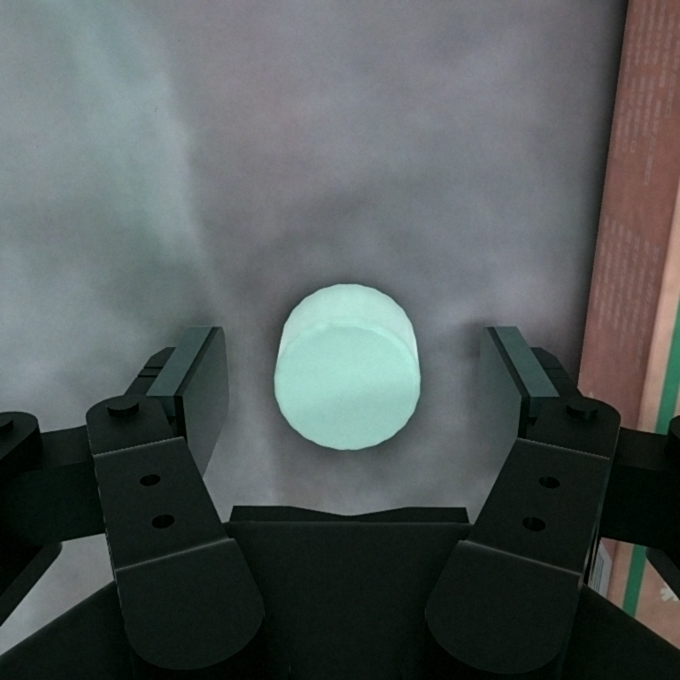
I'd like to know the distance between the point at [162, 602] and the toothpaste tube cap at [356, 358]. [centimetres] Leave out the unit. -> 8.5
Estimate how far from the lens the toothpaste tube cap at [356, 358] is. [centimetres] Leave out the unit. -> 14.3
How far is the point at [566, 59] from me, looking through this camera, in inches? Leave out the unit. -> 5.5
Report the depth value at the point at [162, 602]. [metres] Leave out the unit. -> 0.063
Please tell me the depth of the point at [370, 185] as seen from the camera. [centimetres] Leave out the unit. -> 15.2
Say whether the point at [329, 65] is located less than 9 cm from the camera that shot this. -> No
